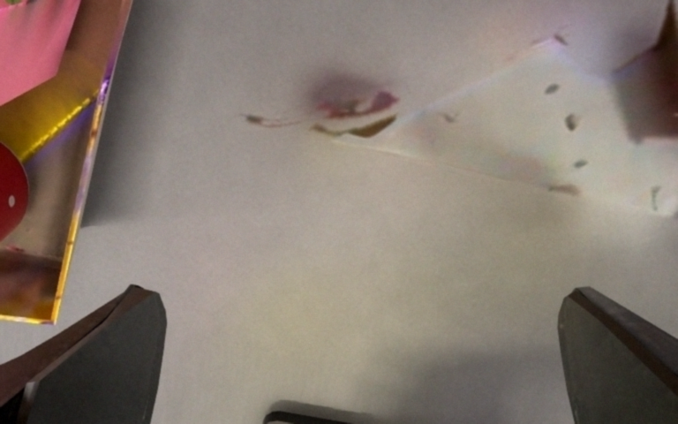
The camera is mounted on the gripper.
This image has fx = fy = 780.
sensor-to-point 136,316 distance: 13.5 cm
point 585,319 camera distance: 13.2 cm
nearer of point 618,331 and point 154,345: point 618,331
more remote of point 41,161 and point 123,390: point 41,161
point 29,421 observed depth: 9.4 cm
Euclidean distance point 585,319 to point 136,316: 7.7 cm
